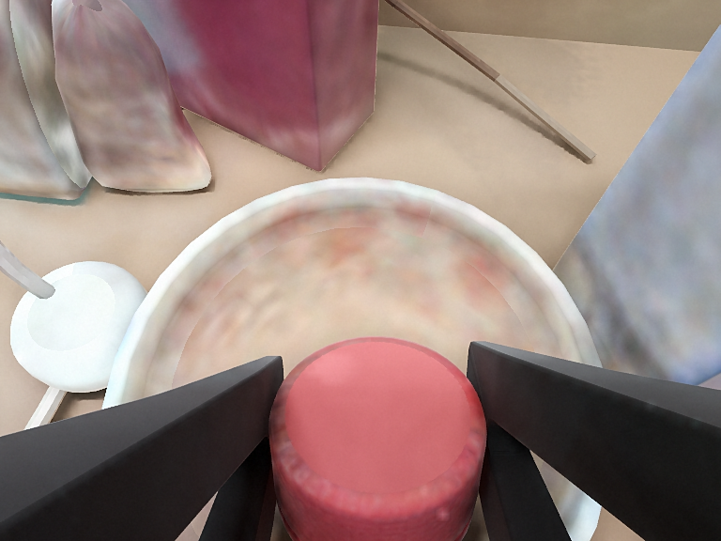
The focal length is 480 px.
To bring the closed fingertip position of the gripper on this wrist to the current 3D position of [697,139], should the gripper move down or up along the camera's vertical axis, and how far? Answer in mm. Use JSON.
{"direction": "up", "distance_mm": 39}

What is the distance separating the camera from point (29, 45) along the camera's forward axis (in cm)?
11.1

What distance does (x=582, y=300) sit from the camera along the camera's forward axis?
10.8 cm

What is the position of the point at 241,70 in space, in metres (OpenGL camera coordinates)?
(-0.031, 0.052, -0.126)

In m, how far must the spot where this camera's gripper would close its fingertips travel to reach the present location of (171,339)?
0.047

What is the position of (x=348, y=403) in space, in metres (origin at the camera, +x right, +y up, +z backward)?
(-0.002, -0.019, -0.069)

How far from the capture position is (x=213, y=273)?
111mm

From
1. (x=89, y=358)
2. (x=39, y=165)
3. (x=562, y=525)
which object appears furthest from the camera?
(x=39, y=165)

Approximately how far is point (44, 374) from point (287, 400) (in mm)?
58

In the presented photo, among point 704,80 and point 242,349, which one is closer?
point 704,80

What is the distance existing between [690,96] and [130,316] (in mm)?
107

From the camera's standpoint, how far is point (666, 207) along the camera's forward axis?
8.0 centimetres

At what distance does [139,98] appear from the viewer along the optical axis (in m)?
0.120

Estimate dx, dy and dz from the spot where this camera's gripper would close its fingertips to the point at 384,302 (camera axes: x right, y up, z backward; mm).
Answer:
(3, 12, -25)

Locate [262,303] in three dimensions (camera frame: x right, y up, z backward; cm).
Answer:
(-2.2, -0.7, -10.8)

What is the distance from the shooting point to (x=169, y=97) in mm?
131

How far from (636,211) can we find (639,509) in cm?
6.6

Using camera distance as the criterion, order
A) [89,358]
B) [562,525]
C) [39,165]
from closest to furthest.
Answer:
[562,525], [89,358], [39,165]

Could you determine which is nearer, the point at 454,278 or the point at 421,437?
the point at 421,437

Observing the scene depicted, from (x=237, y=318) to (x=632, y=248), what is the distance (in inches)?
3.17

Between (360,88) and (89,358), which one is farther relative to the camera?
(360,88)

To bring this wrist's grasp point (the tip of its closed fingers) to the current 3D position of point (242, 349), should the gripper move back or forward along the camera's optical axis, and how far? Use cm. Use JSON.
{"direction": "forward", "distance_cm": 1.9}

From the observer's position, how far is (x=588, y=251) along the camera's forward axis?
103mm

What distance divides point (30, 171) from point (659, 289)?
0.144m

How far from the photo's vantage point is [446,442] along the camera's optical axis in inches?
2.52

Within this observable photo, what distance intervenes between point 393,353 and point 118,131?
98mm

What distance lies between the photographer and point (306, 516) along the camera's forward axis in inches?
2.46
